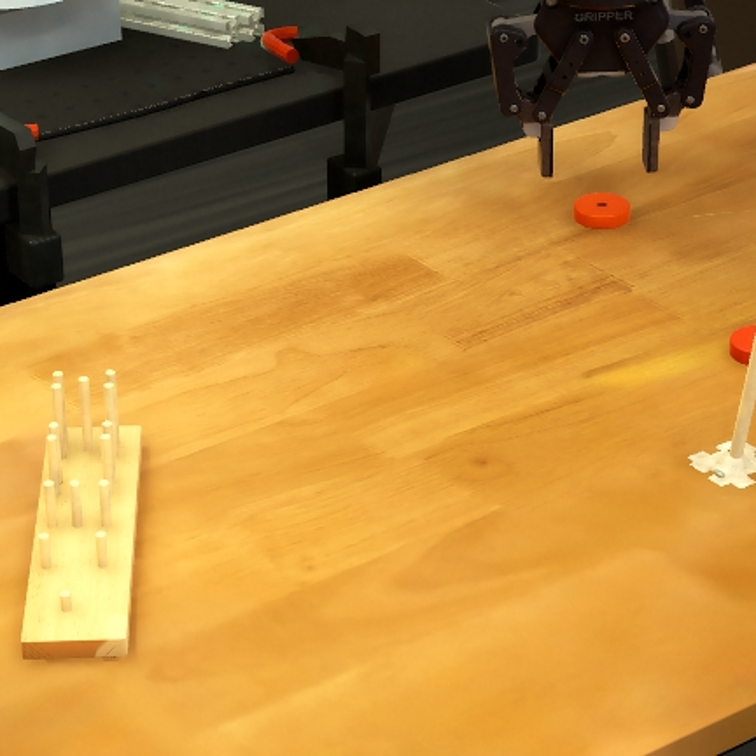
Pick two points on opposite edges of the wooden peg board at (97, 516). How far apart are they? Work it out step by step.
Actual span ≈ 5.4 cm
Edges: (37, 512), (136, 519)
Span in pixels = √((136 − 37)² + (519 − 512)²) = 99 px
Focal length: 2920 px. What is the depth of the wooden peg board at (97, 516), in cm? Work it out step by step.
Distance from the camera = focal length × actual span ÷ span in pixels = 2920 × 5.4 ÷ 99 = 159.3 cm
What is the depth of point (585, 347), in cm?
172.2
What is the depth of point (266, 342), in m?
1.736
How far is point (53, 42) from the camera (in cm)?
208.4
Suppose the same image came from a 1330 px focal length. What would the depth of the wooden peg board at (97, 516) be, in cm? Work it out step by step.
Distance from the camera = focal length × actual span ÷ span in pixels = 1330 × 5.4 ÷ 99 = 72.5 cm
